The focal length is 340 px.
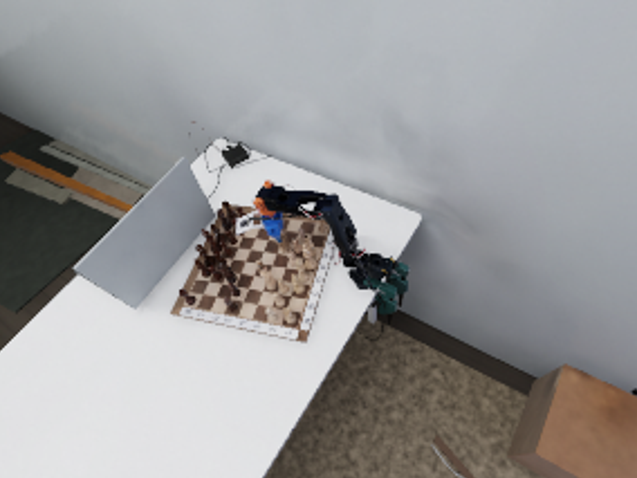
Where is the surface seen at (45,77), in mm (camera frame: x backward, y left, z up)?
(-1918, 1354, 777)

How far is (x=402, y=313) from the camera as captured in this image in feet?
5.151

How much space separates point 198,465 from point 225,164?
0.897m

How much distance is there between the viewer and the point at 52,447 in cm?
75.8

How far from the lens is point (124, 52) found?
1.297 m

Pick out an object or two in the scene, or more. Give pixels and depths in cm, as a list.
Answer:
- grey rectangular panel (131, 261): 86.1 cm

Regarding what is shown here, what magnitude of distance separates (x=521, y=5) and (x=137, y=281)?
0.961 meters

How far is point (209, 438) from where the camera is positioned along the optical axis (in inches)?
28.14

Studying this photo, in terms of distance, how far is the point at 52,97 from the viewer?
210.2cm

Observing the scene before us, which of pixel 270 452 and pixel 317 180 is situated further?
pixel 317 180

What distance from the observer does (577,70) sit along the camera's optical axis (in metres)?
0.553

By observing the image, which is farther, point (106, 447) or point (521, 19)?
point (106, 447)

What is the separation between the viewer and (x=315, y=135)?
1.027 metres

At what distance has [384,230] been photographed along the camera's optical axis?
0.972m

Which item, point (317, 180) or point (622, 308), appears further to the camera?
point (317, 180)

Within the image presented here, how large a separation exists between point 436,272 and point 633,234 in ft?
1.859

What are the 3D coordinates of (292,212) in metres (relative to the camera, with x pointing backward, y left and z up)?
(-0.755, 0.050, 0.048)

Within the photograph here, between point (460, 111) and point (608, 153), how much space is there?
10.55 inches
